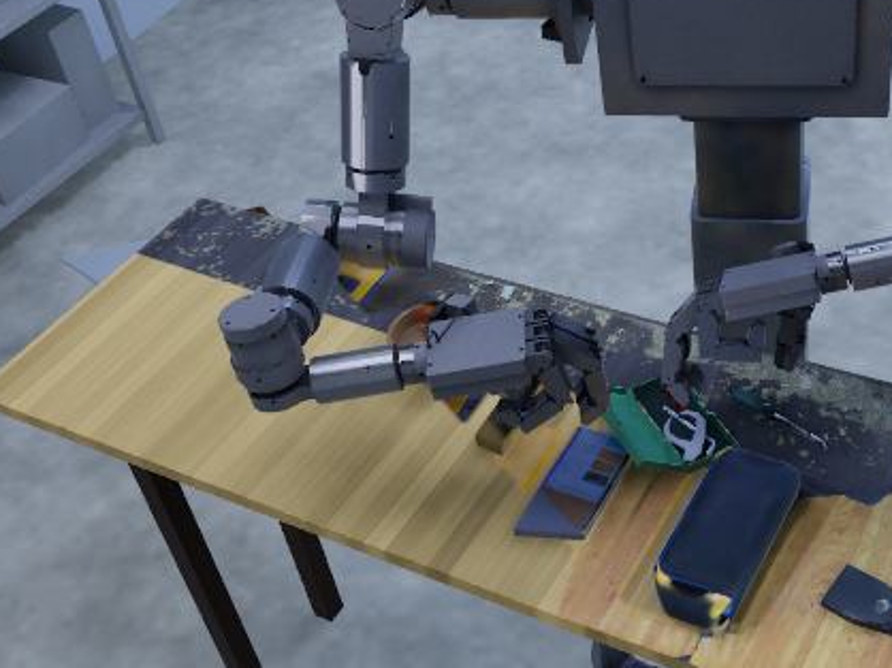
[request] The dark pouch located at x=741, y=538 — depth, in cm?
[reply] Along the camera's viewing axis, the dark pouch located at x=741, y=538 is 143 centimeters out.
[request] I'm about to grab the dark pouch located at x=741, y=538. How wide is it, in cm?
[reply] The width across the dark pouch located at x=741, y=538 works out to 10 centimeters.
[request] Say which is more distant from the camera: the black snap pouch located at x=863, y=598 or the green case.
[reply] Of the black snap pouch located at x=863, y=598 and the green case, the camera is farther from the green case.
